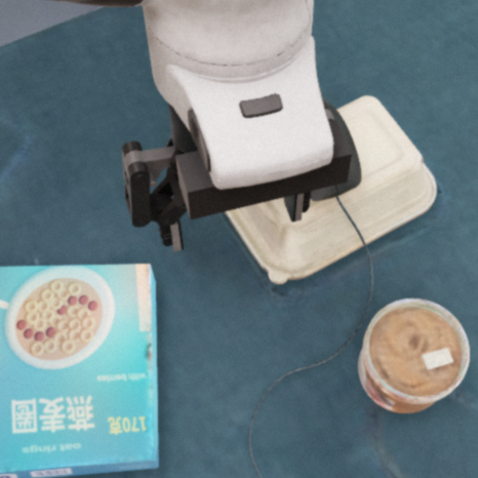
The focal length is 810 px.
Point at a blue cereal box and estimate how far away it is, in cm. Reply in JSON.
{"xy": [57, 369], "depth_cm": 63.6}
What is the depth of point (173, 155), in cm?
50.2
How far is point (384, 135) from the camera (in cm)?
72.6
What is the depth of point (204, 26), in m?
0.39
